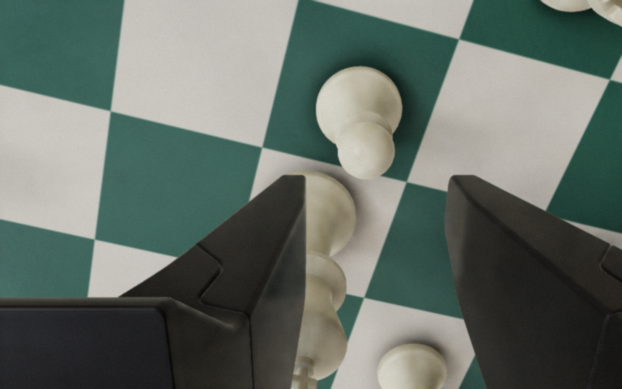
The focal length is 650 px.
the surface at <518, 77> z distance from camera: 0.156m.
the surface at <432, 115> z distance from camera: 0.160m.
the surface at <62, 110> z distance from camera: 0.160m.
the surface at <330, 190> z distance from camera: 0.162m.
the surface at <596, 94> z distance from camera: 0.158m.
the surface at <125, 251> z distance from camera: 0.179m.
